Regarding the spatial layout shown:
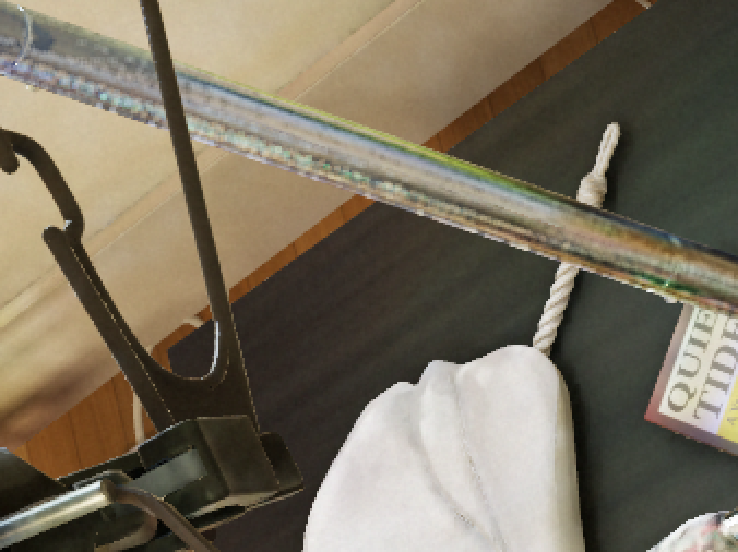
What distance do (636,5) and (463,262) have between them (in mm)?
620

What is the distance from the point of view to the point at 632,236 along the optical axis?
5.635 feet

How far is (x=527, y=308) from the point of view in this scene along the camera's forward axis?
2685mm

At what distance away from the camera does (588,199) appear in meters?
2.644

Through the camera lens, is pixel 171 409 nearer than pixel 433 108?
Yes

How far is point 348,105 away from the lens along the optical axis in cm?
335.2

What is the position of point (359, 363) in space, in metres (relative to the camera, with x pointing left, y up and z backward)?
(0.006, -0.056, -2.780)

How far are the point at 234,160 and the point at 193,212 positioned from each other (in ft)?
6.281

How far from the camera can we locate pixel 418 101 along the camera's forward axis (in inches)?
132.75

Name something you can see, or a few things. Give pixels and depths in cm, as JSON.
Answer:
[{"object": "white twisted rope", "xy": [546, 326], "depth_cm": 265.4}]

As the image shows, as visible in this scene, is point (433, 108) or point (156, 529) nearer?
point (156, 529)

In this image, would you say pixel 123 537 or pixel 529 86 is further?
pixel 529 86

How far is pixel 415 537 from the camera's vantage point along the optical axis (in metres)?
2.616

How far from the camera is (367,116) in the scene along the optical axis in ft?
11.066

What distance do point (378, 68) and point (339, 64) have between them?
0.034 meters

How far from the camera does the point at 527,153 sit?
8.902 ft

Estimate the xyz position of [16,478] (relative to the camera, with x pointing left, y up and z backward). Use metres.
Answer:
(0.108, -0.062, -1.313)

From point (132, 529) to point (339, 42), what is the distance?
202.2 centimetres
